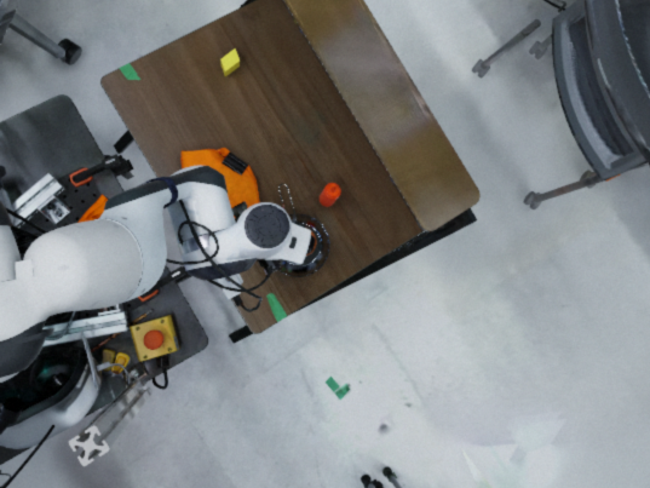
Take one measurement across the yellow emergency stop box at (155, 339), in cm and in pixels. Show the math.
True size ≈ 10.0 cm
Opposite edges: (151, 320), (163, 367)
Size in the image = √((163 - 151)² + (367 - 320)²) = 49 px
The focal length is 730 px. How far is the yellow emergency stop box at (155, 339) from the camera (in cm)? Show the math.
Distance from the camera = focal length · true size / size in the image = 730 · 10.0 / 49 = 149.0 cm
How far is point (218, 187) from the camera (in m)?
1.149
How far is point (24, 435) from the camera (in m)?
1.331
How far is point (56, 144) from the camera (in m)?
1.483
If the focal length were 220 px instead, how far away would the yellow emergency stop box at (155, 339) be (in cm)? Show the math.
Distance from the camera = focal length · true size / size in the image = 220 · 10.0 / 49 = 44.9 cm
